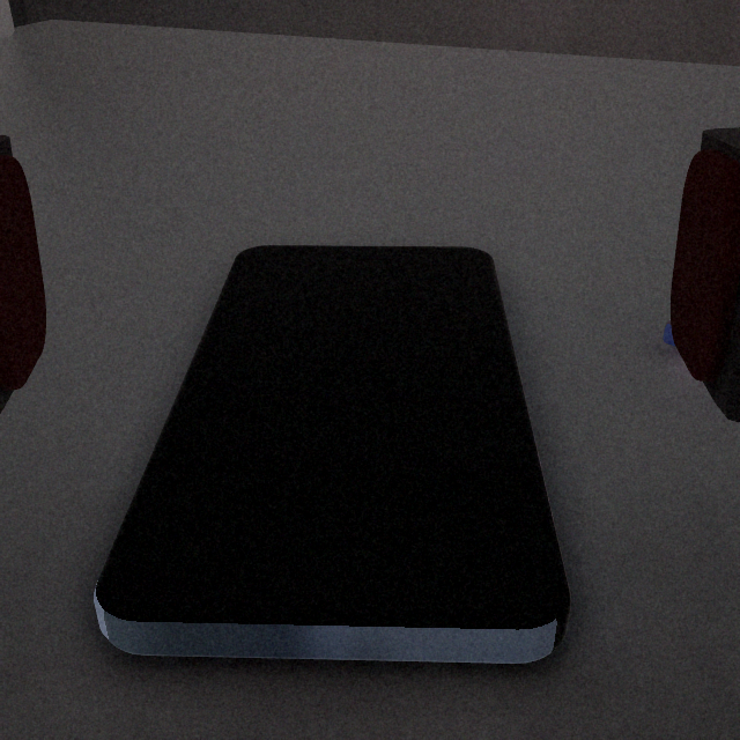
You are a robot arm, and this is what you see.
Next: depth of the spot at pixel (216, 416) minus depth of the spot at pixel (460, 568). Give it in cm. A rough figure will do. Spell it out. Four centimetres
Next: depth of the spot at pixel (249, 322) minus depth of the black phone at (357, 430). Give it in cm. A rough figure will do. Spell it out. Four centimetres
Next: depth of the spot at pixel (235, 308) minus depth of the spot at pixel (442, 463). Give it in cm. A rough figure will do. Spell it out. Six centimetres
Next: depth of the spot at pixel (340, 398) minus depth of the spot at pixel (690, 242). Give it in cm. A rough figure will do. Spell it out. Seven centimetres
